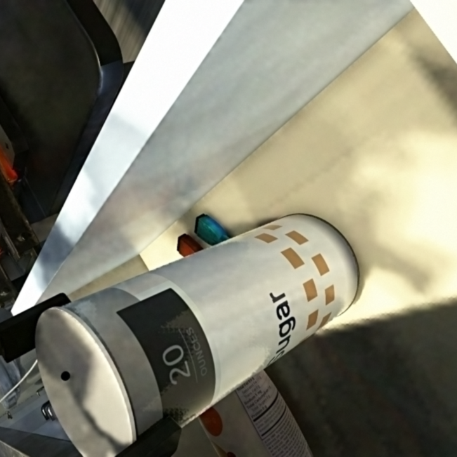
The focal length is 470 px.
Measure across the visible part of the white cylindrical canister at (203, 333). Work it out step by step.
True size ≈ 19.0 cm
Edge pixels: (47, 395), (359, 273)
Size in the image = sqrt((359 - 47)^2 + (395 - 273)^2) = 335 px
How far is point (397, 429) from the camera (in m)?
0.322
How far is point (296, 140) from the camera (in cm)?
28.9
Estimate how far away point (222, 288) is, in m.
0.223
